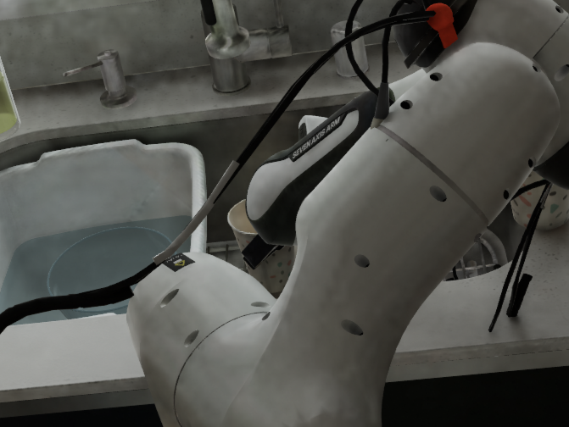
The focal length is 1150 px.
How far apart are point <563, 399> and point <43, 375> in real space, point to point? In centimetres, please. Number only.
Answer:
52.6
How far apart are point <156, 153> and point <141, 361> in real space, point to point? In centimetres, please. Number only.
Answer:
72.6
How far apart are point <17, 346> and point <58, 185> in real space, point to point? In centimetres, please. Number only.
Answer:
40.4
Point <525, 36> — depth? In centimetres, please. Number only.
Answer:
85.0
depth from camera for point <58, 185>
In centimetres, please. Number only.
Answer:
156.3
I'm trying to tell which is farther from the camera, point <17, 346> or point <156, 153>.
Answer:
point <156, 153>
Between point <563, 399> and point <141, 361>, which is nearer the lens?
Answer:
point <141, 361>
